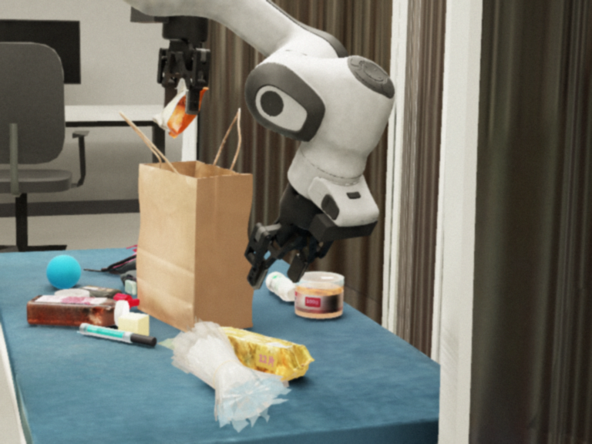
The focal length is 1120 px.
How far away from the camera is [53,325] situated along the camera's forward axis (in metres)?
1.79

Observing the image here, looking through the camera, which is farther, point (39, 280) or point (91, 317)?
point (39, 280)

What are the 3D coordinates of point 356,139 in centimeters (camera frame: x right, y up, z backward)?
(7.4, 10.0, -135.9)

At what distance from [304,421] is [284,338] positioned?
37.1cm

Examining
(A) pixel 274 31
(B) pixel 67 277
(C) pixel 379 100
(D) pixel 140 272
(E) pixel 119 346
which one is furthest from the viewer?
(B) pixel 67 277

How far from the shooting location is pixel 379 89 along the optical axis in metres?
1.34

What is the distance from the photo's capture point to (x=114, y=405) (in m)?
1.42

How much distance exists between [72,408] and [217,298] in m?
0.40

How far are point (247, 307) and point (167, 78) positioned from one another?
1.317 feet

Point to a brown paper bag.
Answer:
[183, 236]

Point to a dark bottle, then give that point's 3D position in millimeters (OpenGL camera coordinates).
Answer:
(53, 309), at (-386, -139, -1776)

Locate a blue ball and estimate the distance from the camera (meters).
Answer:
(58,277), 2.016 meters

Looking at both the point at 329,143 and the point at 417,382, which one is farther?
the point at 417,382

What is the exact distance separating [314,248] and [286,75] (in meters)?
0.27

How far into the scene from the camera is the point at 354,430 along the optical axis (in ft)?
4.46

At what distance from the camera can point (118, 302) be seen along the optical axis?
5.848ft

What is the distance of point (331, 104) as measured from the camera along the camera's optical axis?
1350 millimetres

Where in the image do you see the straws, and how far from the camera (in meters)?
[215, 354], 1.475 meters

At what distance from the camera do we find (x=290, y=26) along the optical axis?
146.3cm

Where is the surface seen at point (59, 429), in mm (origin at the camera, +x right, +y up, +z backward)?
(-282, -248, -1334)

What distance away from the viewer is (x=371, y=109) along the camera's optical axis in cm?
133.9
